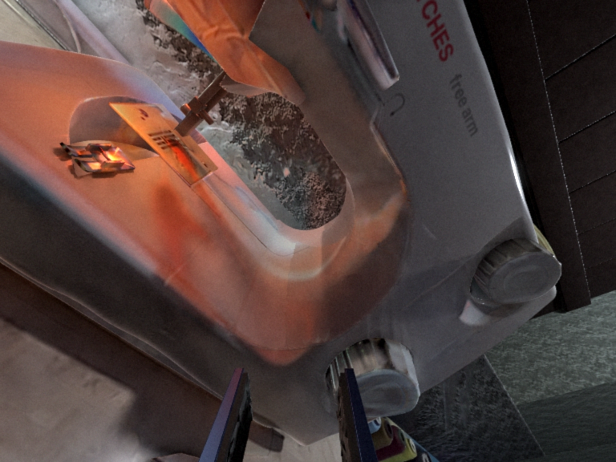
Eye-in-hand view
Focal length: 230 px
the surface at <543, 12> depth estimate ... 0.412 metres
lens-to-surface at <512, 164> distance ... 0.133 metres
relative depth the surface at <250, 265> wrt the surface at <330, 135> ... 0.059 metres
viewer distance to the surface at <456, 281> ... 0.158 metres
